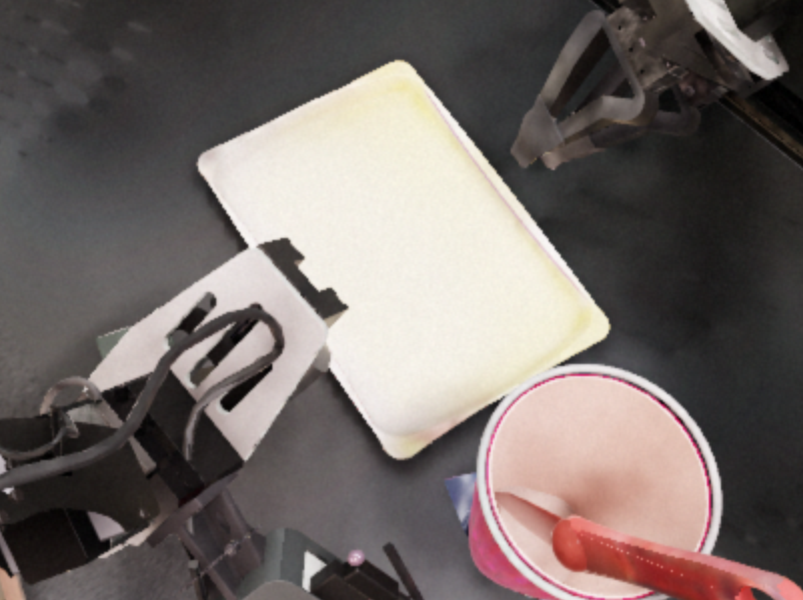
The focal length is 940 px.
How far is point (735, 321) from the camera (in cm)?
51.6
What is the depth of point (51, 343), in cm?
49.6
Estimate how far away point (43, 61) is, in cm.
55.3
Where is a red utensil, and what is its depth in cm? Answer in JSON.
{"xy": [605, 553], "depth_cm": 36.5}
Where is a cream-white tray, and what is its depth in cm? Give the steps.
Location: (443, 267)
Opposite edges: (308, 102), (503, 395)
Apparent size = sqrt((503 - 308)^2 + (395 - 102)^2) = 352 px
Actual size: about 20.3 cm
Depth = focal length * actual size / apparent size = 940 * 20.3 / 352 = 54.2 cm
